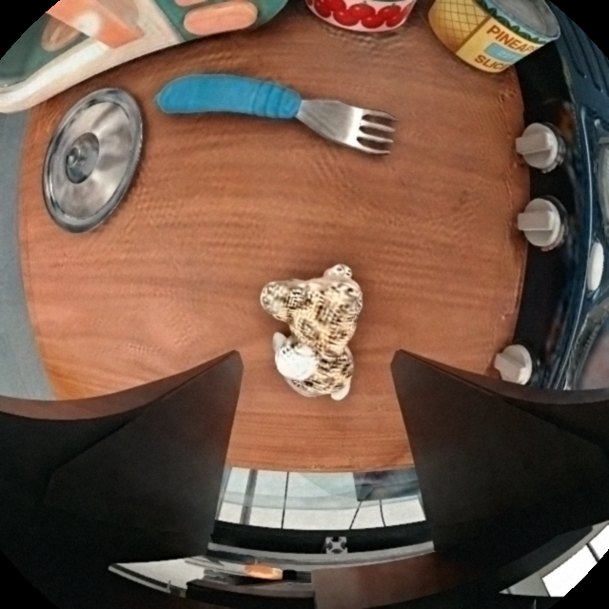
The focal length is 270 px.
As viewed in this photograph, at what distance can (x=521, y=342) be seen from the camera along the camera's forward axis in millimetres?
135

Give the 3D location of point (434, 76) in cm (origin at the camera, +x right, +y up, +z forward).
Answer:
(7.6, 13.2, 10.4)

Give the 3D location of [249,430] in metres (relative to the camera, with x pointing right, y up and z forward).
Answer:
(-0.038, -0.087, 0.169)

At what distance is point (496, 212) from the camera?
0.126 meters

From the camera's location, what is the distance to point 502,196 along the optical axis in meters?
0.123

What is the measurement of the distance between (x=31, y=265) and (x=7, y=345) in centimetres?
13.8

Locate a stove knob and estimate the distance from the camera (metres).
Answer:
(536,150), 0.096 metres

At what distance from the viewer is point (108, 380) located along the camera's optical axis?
0.160 metres

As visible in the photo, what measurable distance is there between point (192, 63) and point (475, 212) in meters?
0.187

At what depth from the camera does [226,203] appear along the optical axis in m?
0.128

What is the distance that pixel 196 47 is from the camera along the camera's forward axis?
9.8 cm

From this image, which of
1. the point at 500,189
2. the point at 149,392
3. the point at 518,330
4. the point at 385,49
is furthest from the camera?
the point at 518,330

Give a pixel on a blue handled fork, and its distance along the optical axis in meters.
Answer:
(334, 123), 0.112 meters

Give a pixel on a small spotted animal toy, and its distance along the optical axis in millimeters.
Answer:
(306, 365), 116 millimeters

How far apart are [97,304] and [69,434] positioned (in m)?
0.164

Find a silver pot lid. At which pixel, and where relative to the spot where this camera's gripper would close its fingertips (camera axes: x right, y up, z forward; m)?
(88, 197), offset (-0.140, 0.089, 0.012)

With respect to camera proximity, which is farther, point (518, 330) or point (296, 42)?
point (518, 330)

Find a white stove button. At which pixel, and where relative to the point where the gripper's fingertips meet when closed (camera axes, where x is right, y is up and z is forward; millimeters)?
(594, 277), offset (164, 38, -17)

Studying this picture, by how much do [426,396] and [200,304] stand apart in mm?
122

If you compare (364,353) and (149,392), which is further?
(364,353)

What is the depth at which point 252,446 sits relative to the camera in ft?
0.568

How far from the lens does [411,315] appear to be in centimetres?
14.5
